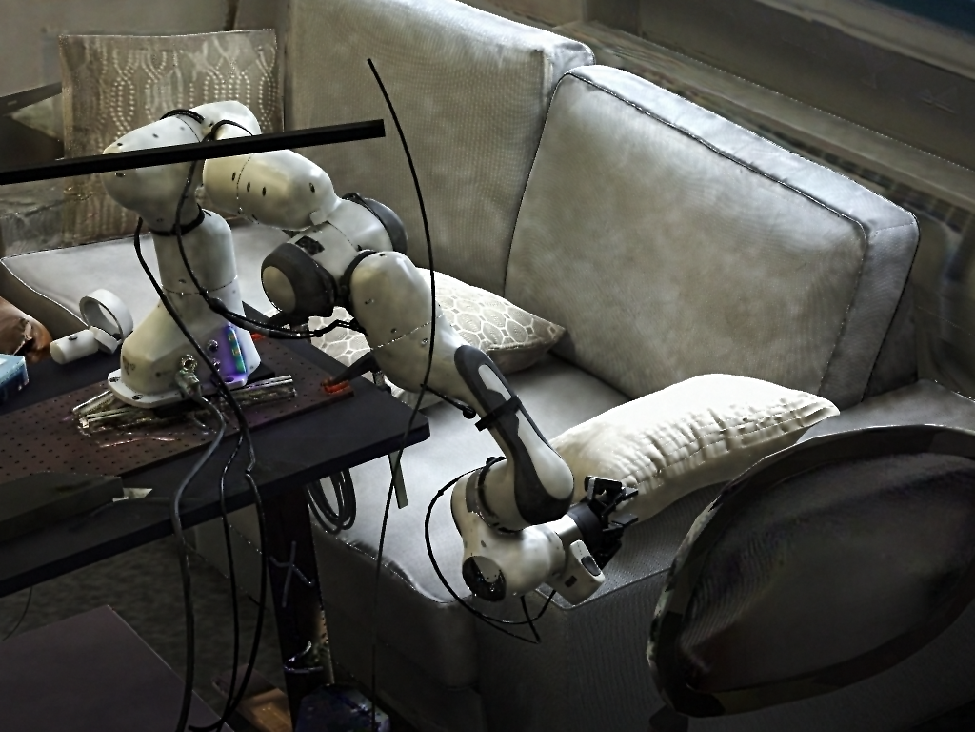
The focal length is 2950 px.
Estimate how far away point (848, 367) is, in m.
4.621
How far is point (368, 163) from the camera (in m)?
5.697
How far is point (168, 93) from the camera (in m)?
5.801
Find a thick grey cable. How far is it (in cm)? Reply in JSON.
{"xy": [219, 419], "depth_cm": 415.4}
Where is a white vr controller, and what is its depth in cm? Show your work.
Position in the image: (89, 311)
Opposite edges: (76, 359), (117, 298)
Apparent span = sqrt((117 - 76)^2 + (359 - 298)^2) = 73 px
True span: about 11.5 cm
Depth = focal length * true span / apparent span = 2950 * 11.5 / 73 = 464.7 cm
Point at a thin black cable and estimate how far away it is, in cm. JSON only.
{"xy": [223, 513], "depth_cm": 401.9}
